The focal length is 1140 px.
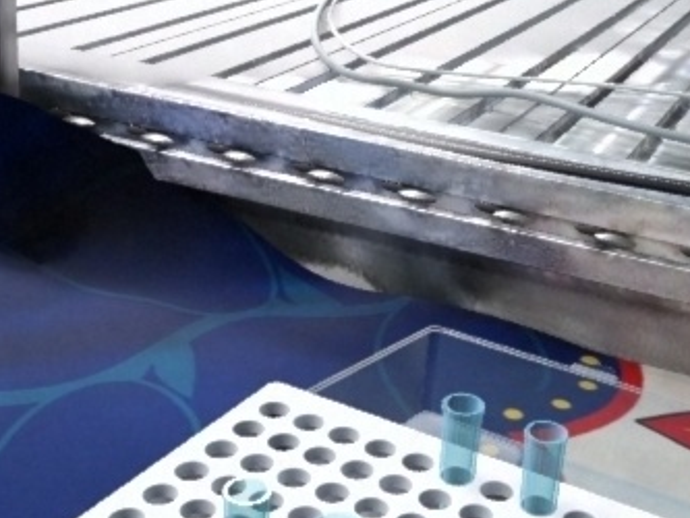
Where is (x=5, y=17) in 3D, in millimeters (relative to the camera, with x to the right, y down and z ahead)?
(-145, -104, 506)

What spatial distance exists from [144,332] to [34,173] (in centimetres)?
10.2

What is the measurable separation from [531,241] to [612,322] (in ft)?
0.16

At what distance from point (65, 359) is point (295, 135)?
12.3 centimetres

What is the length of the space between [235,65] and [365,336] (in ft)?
0.56

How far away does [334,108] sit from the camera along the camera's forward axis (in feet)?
1.62

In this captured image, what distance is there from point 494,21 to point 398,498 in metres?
0.47

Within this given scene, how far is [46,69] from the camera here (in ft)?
1.72

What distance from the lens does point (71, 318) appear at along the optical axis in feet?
1.54

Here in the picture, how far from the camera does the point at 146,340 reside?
453mm

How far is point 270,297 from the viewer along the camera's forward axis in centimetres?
48.5

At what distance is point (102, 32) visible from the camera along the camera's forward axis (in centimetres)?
60.4

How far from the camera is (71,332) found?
0.46 m

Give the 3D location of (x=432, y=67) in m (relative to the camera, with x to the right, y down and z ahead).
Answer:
(0.044, -0.097, 0.573)

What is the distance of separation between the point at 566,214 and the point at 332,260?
0.377 ft

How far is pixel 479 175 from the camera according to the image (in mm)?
439

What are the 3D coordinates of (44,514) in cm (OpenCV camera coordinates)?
(-8.7, 7.5, 35.5)

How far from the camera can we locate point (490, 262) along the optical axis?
0.46 meters
